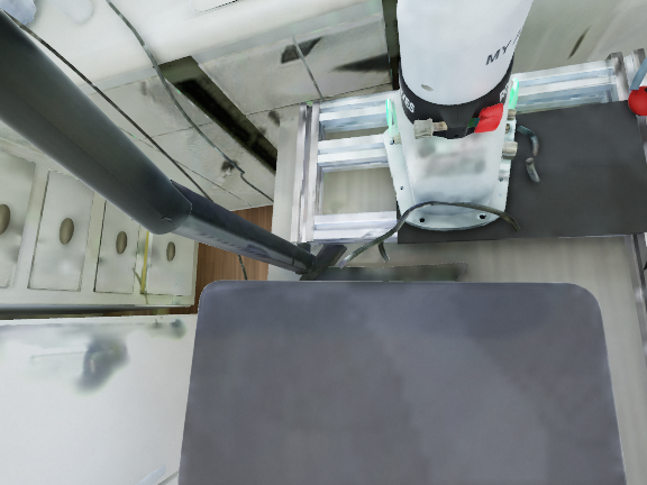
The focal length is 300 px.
[INFO] larger camera distance the point at (x=254, y=182) or the point at (x=562, y=201): The point at (x=254, y=182).
[INFO] distance the point at (x=562, y=201) to the point at (x=272, y=52): 54.1 cm.
[INFO] the point at (x=208, y=226) depth (from camera): 24.8 cm.
[INFO] viewer distance to the drawer at pixel (x=63, y=218): 96.4 cm.
[INFO] estimated depth of the point at (x=137, y=153): 18.8 cm.
[INFO] more distant of the point at (x=45, y=179) / the point at (x=643, y=357): The point at (x=45, y=179).
